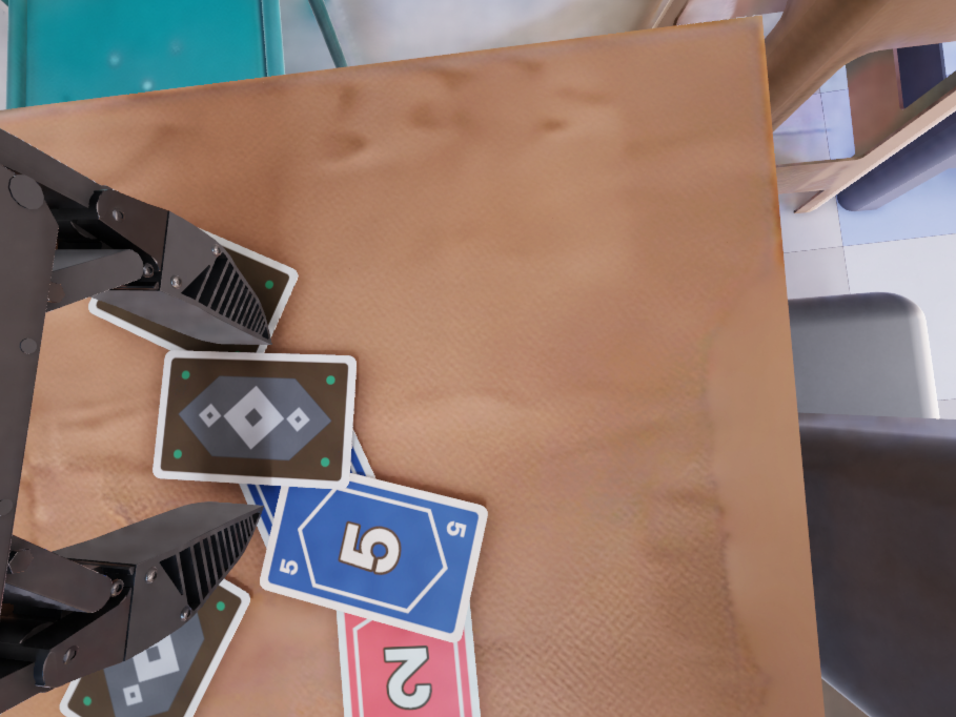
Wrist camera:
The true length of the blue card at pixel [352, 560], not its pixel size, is 3.3 inches.
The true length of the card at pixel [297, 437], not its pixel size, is 3.3 inches.
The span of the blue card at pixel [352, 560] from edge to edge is 2.1 inches.
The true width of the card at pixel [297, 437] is 2.1 inches.
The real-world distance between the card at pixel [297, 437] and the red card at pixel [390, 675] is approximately 4.0 inches.
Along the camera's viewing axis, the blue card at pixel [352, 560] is 6.7 inches out.
